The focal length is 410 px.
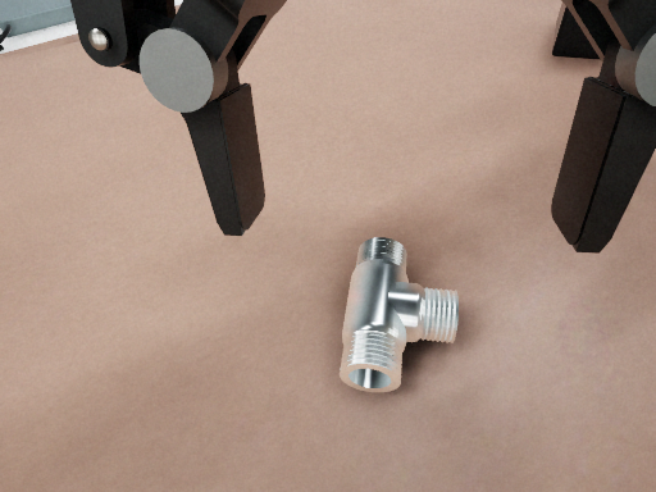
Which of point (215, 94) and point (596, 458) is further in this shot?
point (596, 458)

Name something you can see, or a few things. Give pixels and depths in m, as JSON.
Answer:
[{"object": "silver metal fitting", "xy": [391, 313], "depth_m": 0.140}]

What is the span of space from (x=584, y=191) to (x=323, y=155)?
0.169 metres

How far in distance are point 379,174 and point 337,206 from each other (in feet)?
0.115

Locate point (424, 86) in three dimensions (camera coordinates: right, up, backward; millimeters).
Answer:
(71, 117, -299)

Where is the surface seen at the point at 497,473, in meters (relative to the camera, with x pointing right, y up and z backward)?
(0.051, -0.069, -0.123)

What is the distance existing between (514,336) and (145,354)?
14.4 cm

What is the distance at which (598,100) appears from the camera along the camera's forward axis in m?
0.093

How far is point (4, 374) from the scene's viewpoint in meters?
0.161

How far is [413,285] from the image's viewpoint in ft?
0.484

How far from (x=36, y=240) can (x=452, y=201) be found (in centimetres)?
22.0

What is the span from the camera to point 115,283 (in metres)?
0.190

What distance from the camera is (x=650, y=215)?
0.191 m

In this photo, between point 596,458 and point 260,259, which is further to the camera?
point 260,259

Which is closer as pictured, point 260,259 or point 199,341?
point 199,341

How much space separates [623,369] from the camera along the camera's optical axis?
0.142 m

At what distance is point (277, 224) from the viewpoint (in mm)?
209

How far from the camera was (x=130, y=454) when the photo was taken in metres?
0.136
